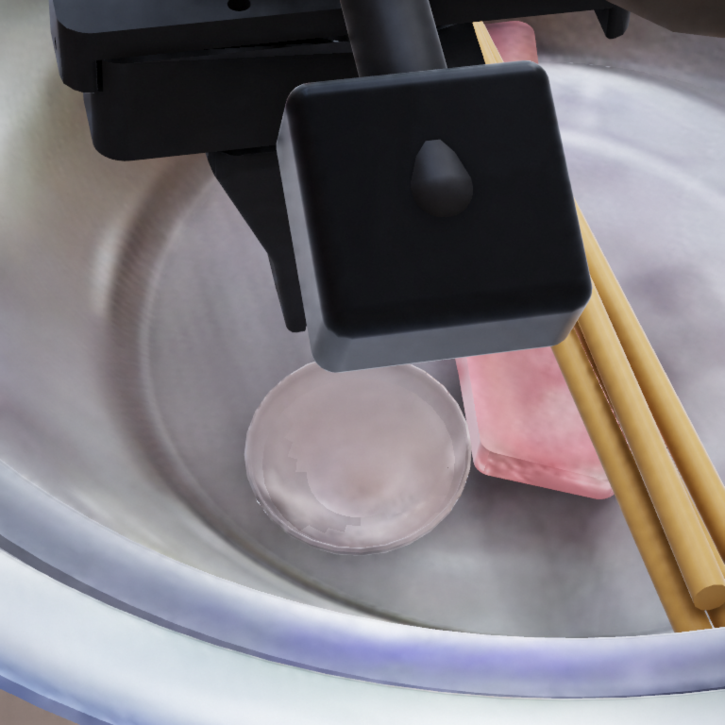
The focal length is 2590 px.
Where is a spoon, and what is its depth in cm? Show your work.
Location: (320, 464)
Opposite edges: (244, 456), (470, 462)
Size in the image = √((470 − 244)² + (462 − 456)²) = 226 px
Real size ≈ 4.4 cm
Depth = focal length × real size ÷ size in the image = 2590 × 4.4 ÷ 226 = 50.4 cm
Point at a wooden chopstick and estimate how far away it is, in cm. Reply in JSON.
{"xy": [629, 398], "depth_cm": 48.8}
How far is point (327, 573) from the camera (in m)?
0.52
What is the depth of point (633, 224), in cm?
57.9
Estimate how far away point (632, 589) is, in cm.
51.2
